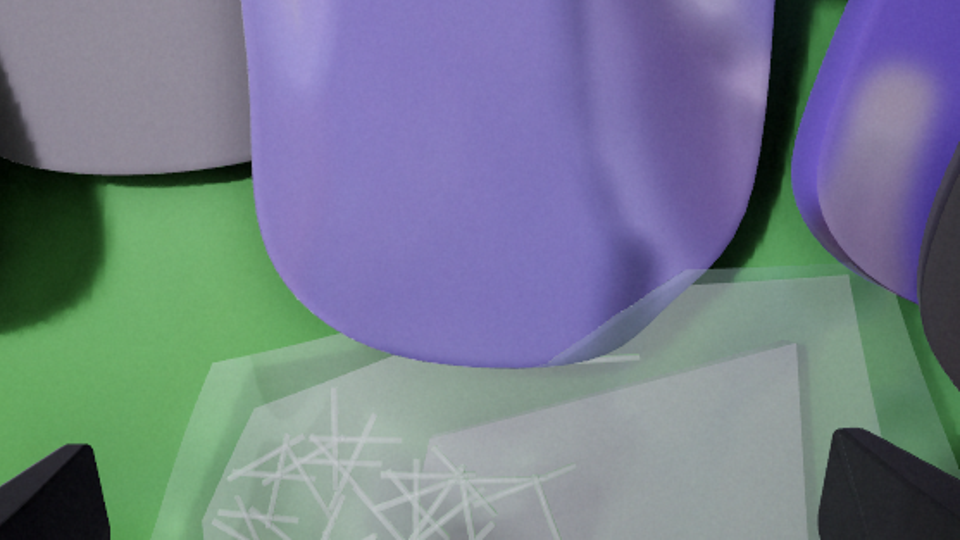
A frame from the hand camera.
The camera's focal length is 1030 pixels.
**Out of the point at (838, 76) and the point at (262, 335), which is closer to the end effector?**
The point at (262, 335)

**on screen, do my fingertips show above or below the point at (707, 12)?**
Below

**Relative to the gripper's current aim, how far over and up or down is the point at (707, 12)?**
Right: 34 mm; up: 38 mm

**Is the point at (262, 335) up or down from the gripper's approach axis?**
Down

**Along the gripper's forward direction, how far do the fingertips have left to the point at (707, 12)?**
About 49 mm

